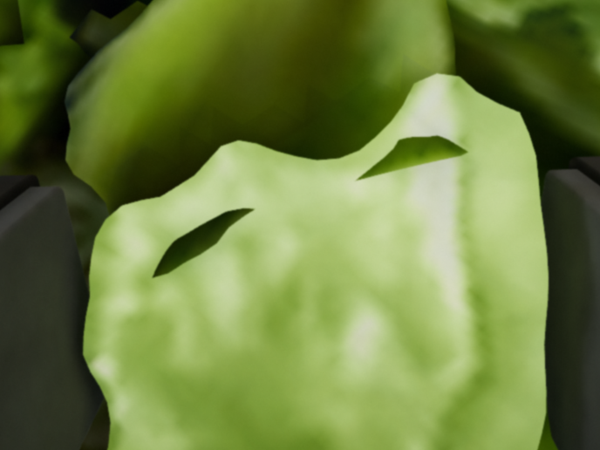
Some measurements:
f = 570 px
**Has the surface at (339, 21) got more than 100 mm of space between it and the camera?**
No.

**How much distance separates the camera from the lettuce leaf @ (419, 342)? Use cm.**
5.8 cm.

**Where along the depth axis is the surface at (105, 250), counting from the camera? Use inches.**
It's about 2.4 in away.

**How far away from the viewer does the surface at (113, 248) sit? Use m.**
Looks like 0.062 m.

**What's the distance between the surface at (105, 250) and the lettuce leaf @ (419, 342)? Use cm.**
3.5 cm or so.

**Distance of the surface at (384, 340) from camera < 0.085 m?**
Yes.

